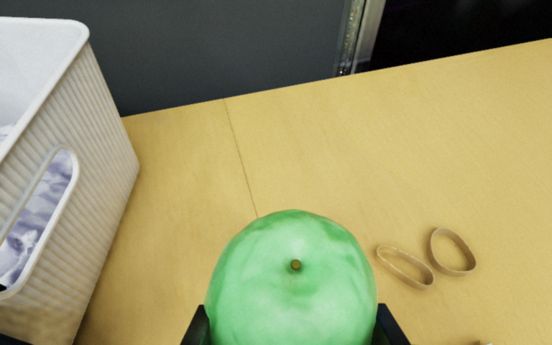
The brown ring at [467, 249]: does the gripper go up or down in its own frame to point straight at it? down
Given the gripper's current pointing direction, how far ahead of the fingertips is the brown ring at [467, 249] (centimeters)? about 15.2 centimeters
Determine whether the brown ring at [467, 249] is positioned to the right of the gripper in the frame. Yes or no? yes
